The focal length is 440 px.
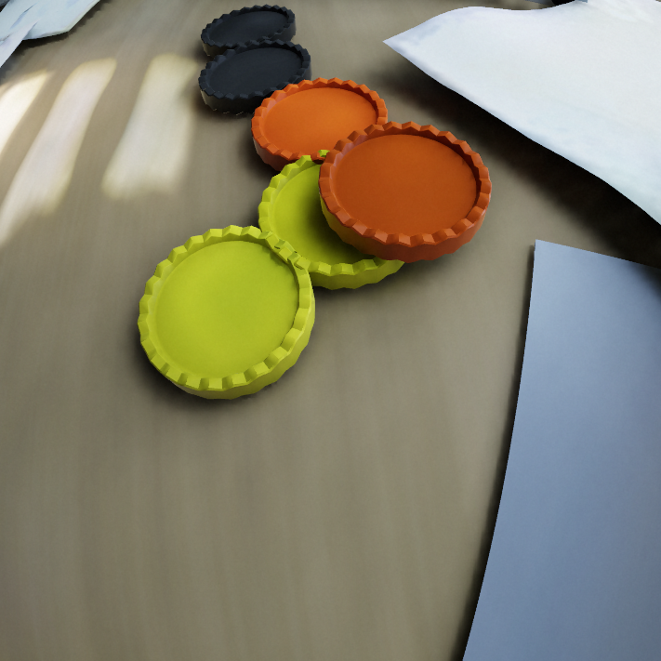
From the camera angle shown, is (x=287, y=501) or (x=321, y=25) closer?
(x=287, y=501)

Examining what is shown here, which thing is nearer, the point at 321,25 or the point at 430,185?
the point at 430,185

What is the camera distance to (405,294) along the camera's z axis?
81 mm

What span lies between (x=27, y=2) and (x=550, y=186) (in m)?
0.316

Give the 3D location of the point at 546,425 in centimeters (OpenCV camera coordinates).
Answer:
(3.5, 1.6, 6.6)

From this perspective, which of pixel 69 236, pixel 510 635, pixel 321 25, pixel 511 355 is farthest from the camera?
pixel 321 25

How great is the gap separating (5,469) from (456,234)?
0.101 metres

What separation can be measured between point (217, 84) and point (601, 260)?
0.110 metres

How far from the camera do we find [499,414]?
0.070 metres

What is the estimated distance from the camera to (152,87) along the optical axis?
0.120 meters

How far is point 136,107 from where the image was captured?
4.58 inches

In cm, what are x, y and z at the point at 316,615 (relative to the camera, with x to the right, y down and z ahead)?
(-0.3, 4.4, 5.9)

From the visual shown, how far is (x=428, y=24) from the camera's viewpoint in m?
0.102

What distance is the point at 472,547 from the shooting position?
6.1 centimetres

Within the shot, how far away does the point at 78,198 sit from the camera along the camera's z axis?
101 mm

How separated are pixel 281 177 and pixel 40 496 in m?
0.082

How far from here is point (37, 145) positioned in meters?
0.116
